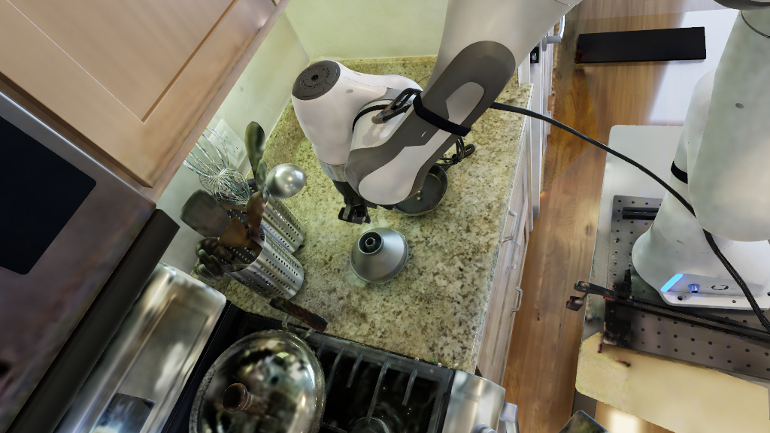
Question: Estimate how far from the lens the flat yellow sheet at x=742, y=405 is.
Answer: It's about 66.8 cm away.

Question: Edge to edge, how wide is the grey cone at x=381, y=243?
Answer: About 13.2 cm, judging by the image.

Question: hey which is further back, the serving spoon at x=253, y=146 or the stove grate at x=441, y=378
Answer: The serving spoon is the farther one.

